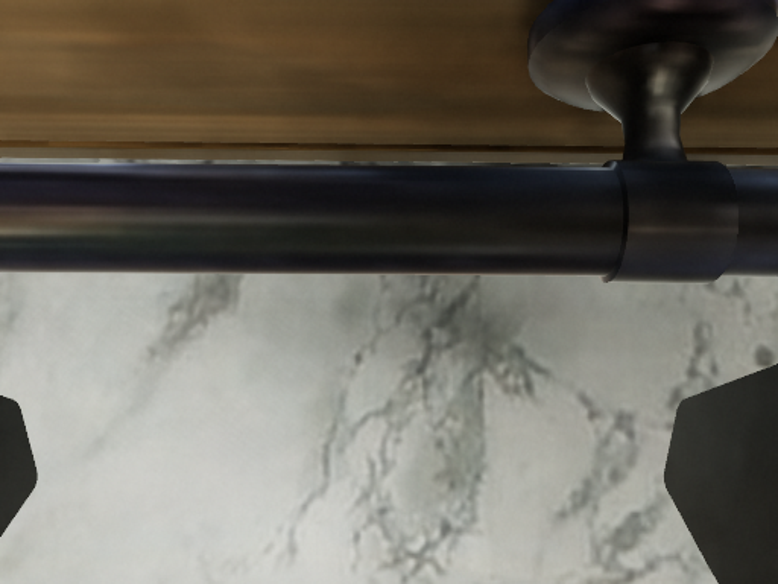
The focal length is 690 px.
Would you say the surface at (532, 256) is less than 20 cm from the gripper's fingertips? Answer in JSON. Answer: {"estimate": true}
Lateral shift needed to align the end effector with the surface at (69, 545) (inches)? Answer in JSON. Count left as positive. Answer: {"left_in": 3.6}
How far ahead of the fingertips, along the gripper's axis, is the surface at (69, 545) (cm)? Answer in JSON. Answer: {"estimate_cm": 9.0}
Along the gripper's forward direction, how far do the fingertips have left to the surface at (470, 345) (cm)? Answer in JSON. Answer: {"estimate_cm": 12.5}
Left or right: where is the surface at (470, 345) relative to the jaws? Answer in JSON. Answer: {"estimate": "right"}
